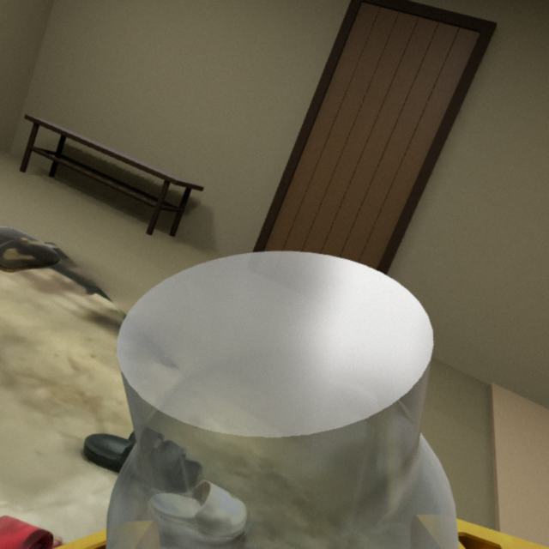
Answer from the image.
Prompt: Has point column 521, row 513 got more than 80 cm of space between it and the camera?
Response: Yes.

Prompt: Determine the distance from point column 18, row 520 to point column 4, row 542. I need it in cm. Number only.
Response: 5.6

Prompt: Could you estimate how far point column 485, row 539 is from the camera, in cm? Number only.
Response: 7.7

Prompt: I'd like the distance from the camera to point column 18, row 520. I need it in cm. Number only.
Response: 85.4

